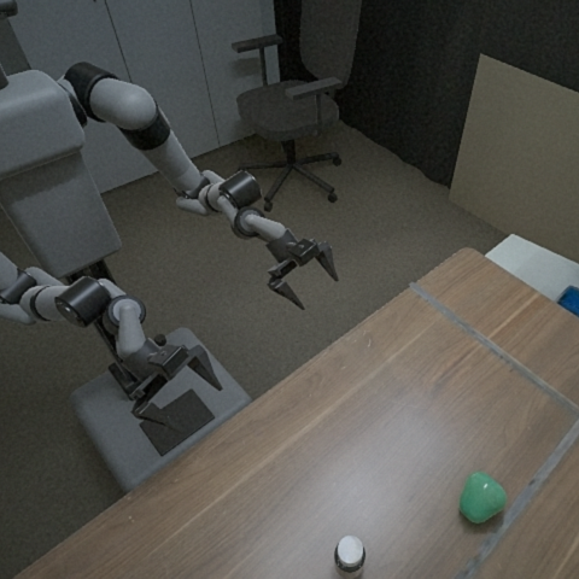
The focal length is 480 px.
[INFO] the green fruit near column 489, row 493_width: 71 mm.
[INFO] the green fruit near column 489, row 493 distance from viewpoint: 760 mm.
